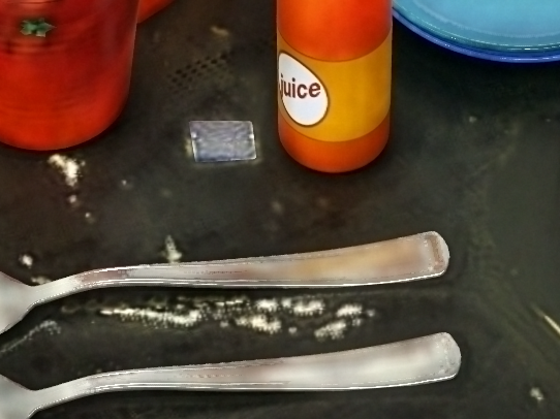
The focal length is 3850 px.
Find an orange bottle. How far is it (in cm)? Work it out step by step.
Location: (352, 103)
Endpoints: (278, 86), (390, 86)
Span in pixels = 390 - 278 = 112 px
Physical span ≈ 3.2 cm
Distance from the camera = focal length × physical span / span in pixels = 3850 × 3.2 / 112 = 110.0 cm
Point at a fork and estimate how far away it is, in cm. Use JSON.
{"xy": [6, 407], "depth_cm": 106.9}
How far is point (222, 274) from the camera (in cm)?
109.4
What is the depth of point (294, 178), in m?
1.122
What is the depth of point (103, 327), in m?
1.089
